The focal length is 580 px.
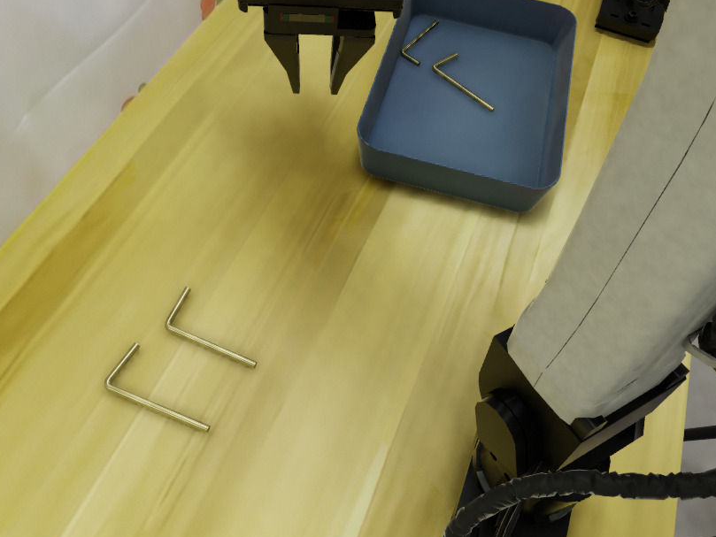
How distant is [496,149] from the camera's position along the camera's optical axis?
562 millimetres

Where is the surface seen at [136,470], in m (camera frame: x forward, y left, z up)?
(0.384, 0.148, -0.135)

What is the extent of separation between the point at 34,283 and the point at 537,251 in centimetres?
41.4

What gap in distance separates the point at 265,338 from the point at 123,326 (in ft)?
0.353

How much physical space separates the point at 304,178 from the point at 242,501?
28.0 centimetres

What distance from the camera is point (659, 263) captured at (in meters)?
0.187

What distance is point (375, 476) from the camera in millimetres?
395

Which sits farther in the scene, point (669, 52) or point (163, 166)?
point (163, 166)

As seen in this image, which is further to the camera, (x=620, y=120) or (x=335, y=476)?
(x=620, y=120)

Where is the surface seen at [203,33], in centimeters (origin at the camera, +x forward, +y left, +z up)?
(62.1, 16.5, 25.1)

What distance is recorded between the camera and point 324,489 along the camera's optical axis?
0.387 metres

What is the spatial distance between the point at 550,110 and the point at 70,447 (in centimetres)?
51.8

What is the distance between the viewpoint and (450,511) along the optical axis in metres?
0.387

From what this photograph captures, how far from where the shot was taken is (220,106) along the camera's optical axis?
567mm

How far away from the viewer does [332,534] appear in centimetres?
37.3

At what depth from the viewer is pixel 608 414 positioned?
260 millimetres

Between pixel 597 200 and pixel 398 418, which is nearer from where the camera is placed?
pixel 597 200
